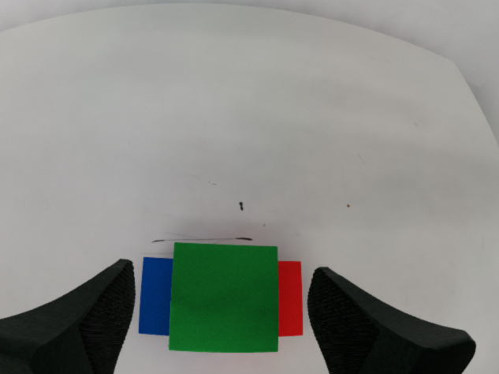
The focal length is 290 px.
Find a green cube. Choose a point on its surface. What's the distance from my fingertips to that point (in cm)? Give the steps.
Where the fingertips would meet: at (224, 289), depth ≈ 11.4 cm
Green cube: at (218, 285), depth ≈ 12.5 cm
Ahead = object depth − fingertip depth = 12.5 − 11.4 = 1.1 cm
Right of the fingertips ≈ -0.2 cm
Down from the fingertips ≈ 0.1 cm
Straight-line distance = √(ahead² + right² + down²) = √(1.1² + (-0.2)² + 0.1²) = 1.1 cm
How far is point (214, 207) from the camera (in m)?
0.245
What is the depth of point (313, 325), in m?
0.109
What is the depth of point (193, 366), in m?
0.200
